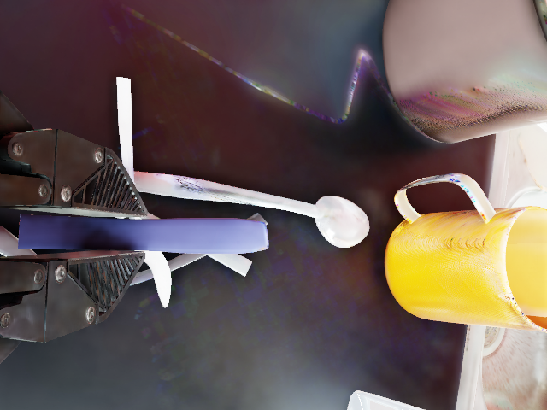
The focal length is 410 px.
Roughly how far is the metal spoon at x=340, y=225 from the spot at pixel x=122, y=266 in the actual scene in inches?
6.5 in.

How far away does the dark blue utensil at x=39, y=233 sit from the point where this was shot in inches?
7.0 in.

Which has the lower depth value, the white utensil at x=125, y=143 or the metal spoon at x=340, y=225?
The white utensil.

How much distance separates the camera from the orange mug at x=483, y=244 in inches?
10.0 in.

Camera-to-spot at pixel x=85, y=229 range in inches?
7.4 in.

